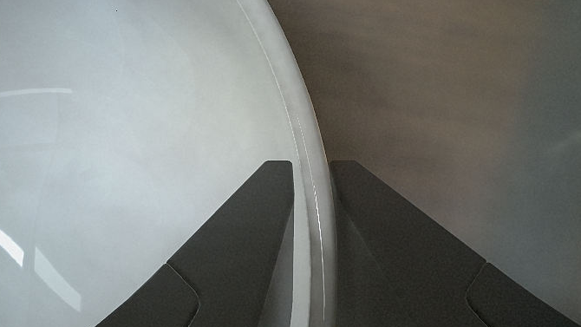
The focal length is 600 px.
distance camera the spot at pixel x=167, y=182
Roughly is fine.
roughly 0.14m
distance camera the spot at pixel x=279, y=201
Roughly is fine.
roughly 0.07m
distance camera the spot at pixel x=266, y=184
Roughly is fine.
roughly 0.08m
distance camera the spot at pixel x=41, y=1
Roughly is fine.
roughly 0.13m
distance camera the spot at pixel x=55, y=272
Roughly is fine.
roughly 0.15m
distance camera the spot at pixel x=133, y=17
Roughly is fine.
roughly 0.13m
